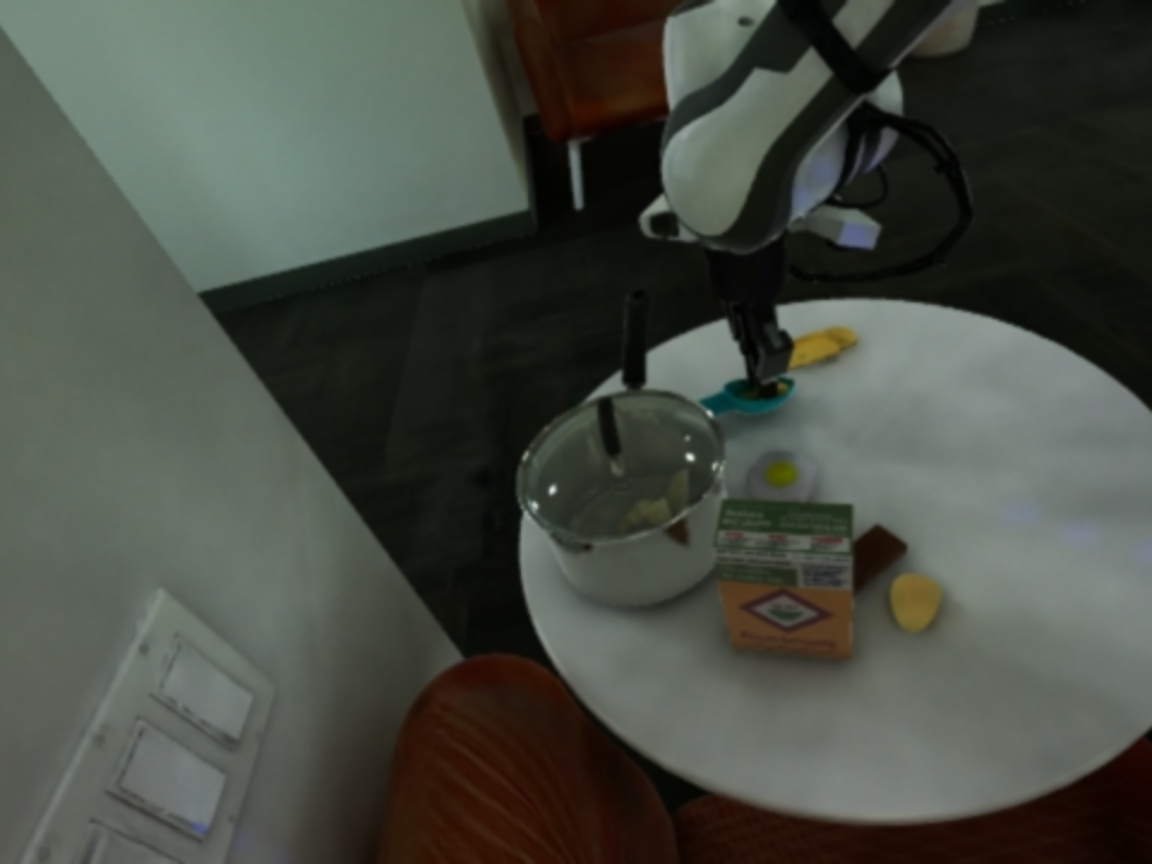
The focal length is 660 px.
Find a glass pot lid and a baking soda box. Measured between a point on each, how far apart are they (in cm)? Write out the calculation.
Glass pot lid: pixel (637, 454), depth ≈ 53.1 cm
Baking soda box: pixel (766, 598), depth ≈ 45.5 cm
Gap in the image plane ≈ 13.4 cm
Depth gap = 53.1 - 45.5 = 7.6 cm
Straight-line distance = √(gap in the image plane² + depth gap²) = √(13.4² + 7.6²) = 15.4 cm
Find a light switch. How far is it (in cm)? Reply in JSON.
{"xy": [176, 793], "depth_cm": 32.5}
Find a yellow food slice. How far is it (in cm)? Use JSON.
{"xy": [915, 594], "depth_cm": 51.0}
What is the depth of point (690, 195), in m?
0.41
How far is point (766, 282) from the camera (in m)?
0.58
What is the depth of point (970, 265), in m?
2.17
